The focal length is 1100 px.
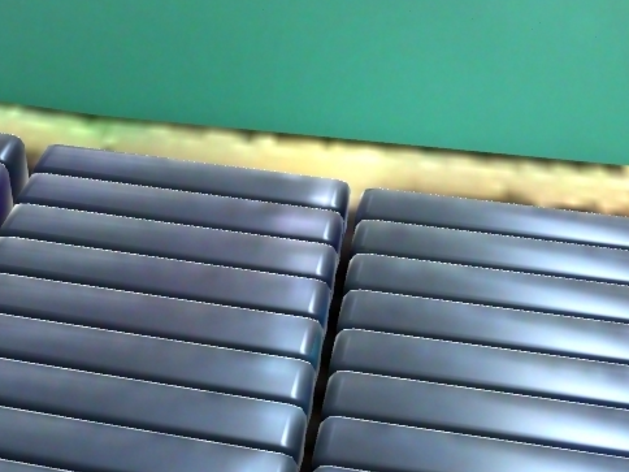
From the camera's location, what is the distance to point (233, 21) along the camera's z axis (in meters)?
0.425

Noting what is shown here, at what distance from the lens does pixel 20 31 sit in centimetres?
41.0

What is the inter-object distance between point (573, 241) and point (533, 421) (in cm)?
6.4

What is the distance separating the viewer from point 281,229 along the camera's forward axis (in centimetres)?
29.0

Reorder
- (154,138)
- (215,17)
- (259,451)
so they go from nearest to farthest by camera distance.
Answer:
1. (259,451)
2. (154,138)
3. (215,17)

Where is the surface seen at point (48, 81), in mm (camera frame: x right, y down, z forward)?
(-93, -54, 387)

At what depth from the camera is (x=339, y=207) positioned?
11.74 inches

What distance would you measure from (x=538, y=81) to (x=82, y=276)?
0.204 m

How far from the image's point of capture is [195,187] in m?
0.304

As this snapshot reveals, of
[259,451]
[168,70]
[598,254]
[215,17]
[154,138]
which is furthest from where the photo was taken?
[215,17]

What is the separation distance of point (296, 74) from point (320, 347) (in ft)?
0.522

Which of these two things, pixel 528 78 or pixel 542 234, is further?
pixel 528 78

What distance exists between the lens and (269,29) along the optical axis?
1.386 feet

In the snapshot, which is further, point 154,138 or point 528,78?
point 528,78

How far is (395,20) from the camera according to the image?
1.423 feet

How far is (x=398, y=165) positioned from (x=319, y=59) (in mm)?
82

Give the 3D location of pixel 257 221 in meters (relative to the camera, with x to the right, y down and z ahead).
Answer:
(-0.015, -0.004, 0.292)

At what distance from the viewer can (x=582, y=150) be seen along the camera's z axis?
0.376m

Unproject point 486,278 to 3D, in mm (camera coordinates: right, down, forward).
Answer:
(43, 11, 275)

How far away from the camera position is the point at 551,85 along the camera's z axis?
1.331ft

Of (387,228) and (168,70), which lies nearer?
(387,228)

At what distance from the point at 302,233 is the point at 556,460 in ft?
0.301

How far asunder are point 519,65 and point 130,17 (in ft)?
0.489
